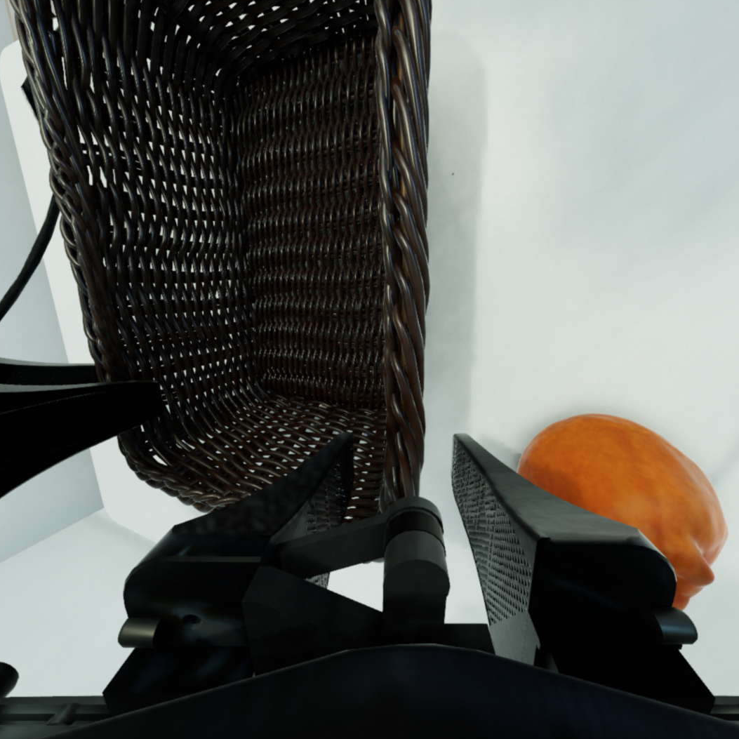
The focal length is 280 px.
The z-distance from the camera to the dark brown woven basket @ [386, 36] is 7.0 centimeters.
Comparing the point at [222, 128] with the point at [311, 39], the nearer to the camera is the point at [311, 39].
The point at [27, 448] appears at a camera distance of 15.3 centimeters.
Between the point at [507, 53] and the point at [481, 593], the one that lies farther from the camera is the point at [481, 593].
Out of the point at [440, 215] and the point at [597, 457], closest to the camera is the point at [597, 457].
